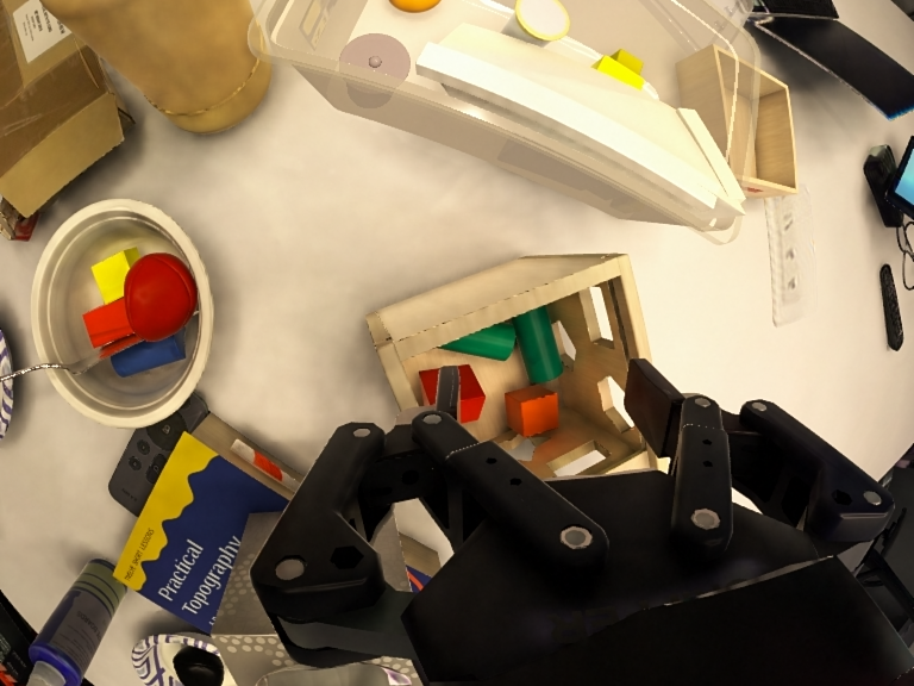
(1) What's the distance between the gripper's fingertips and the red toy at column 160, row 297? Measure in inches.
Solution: 8.9
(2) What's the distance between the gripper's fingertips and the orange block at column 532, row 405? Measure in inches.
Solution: 6.4
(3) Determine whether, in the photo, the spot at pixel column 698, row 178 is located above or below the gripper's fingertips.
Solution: above
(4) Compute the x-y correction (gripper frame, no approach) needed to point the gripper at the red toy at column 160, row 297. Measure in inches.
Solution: left by 8.4, up by 0.7
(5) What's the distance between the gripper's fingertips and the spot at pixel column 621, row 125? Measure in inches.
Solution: 6.5
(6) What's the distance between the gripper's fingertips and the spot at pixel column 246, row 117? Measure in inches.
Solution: 11.4
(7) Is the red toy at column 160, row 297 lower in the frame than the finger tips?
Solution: no
